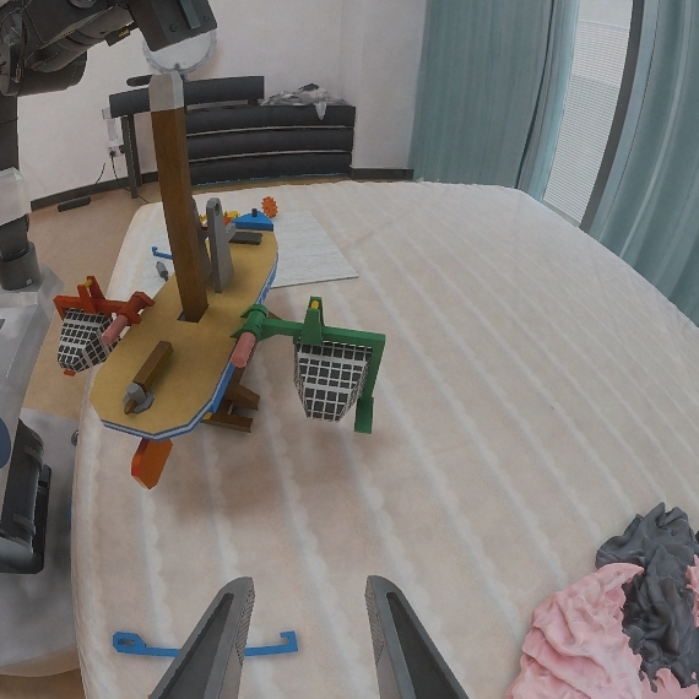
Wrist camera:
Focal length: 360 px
* **gripper lateral delta to the mast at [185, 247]:** Left by 11.2 centimetres.
* **sideways move to the long thin blue bar at [142, 648]:** Left by 14.9 centimetres.
* **sideways move to the dark garment at [632, 592]:** Right by 33.5 centimetres.
* **the surface at [232, 467] L-R distance from jaws:** Left by 8.7 centimetres.
* **the long thin blue bar at [142, 648] vertical misalignment, end effector frame:** Down by 21.8 centimetres.
